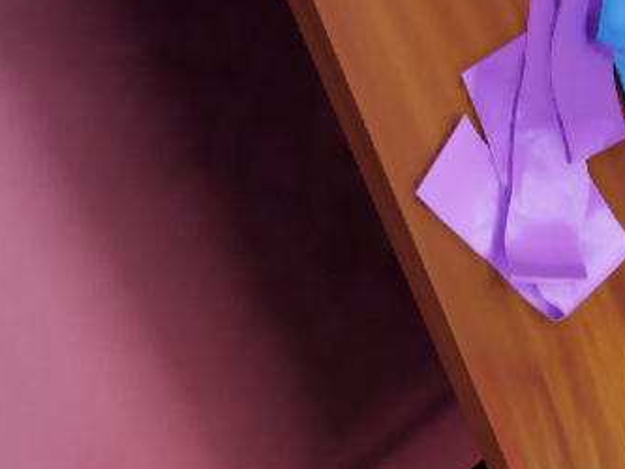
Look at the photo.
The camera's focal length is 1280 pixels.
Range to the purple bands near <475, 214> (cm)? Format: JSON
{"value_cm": 70.2}
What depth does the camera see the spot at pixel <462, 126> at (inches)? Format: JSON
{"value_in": 26.8}
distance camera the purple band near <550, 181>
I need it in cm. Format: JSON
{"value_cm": 71.0}
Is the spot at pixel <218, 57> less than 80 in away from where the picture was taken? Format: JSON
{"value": true}
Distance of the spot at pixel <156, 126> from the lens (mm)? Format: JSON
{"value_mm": 1392}
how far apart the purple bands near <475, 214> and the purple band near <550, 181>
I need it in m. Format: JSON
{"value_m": 0.046}
